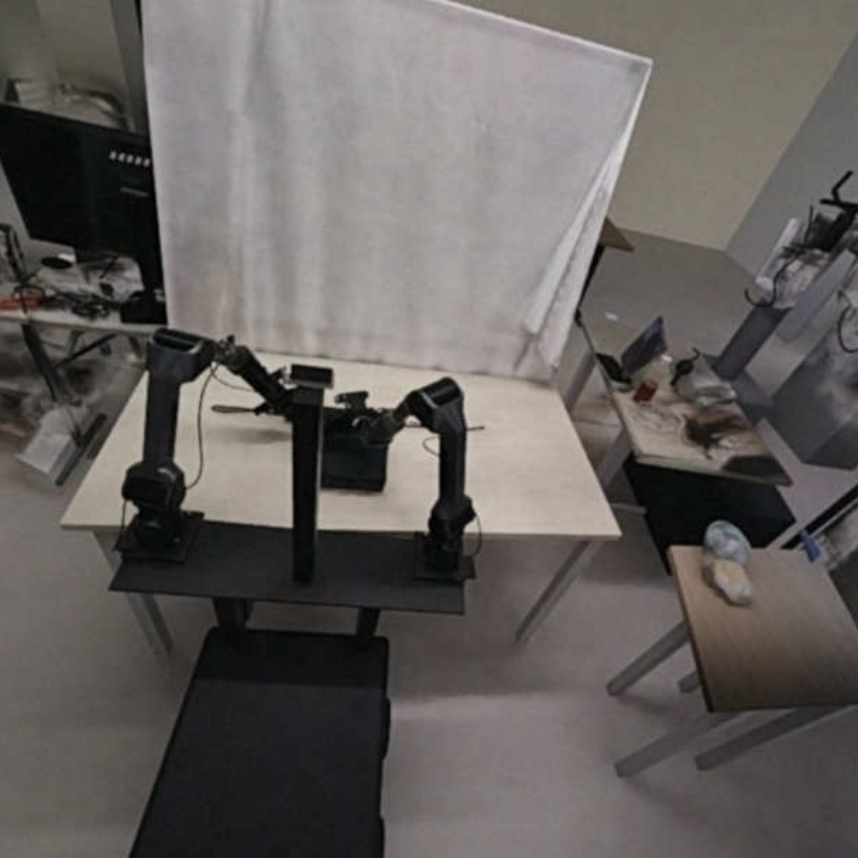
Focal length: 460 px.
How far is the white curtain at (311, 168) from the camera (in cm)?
119.9
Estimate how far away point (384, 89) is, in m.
1.110
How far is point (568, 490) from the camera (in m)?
1.383
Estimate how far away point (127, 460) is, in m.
1.133
